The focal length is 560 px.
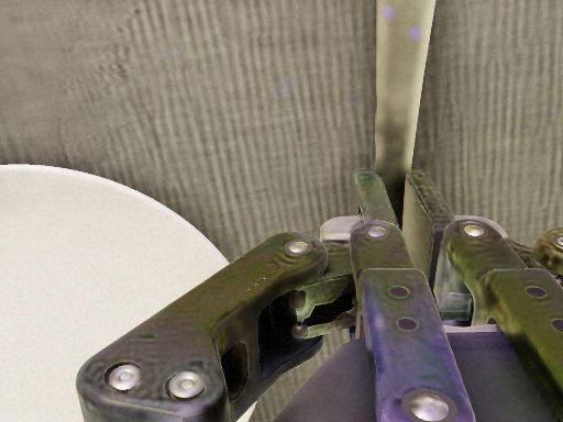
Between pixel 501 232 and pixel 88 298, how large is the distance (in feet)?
0.430

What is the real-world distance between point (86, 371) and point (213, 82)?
10.4 centimetres

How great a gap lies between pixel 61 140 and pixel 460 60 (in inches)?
4.87

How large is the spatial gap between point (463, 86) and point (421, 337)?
10.6cm

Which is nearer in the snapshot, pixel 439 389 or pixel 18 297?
pixel 439 389

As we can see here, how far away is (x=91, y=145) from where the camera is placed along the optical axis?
17.5 cm

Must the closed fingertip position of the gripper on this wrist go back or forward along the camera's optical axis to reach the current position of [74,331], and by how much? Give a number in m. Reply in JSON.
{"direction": "forward", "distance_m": 0.022}

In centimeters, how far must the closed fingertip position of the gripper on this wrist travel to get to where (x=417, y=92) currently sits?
3.4

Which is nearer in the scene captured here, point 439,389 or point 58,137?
point 439,389

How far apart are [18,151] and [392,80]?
11.5 cm

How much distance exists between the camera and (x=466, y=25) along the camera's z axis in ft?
0.531

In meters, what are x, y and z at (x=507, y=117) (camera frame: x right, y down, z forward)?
(0.070, -0.029, 0.173)

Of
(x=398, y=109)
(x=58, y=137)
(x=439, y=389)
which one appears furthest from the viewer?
(x=58, y=137)

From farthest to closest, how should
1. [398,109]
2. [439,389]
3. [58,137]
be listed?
1. [58,137]
2. [398,109]
3. [439,389]

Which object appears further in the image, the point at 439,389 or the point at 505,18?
the point at 505,18

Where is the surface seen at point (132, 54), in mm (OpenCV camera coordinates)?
(-44, -46, 164)

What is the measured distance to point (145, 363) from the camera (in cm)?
8.8

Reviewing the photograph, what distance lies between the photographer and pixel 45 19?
15.9 centimetres

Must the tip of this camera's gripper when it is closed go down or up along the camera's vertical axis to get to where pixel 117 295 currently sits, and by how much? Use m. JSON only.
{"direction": "down", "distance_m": 0.032}

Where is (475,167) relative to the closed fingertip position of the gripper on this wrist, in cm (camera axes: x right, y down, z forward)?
(3.0, -1.0, 1.0)

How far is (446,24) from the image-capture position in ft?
0.531

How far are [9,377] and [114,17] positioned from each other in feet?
0.434

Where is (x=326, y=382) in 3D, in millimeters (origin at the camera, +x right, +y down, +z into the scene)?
(7, 27, 87)

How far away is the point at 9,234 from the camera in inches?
6.96

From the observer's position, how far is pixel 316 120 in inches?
6.82

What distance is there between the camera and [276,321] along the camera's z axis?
4.93 inches

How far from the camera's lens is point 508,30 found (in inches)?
6.39
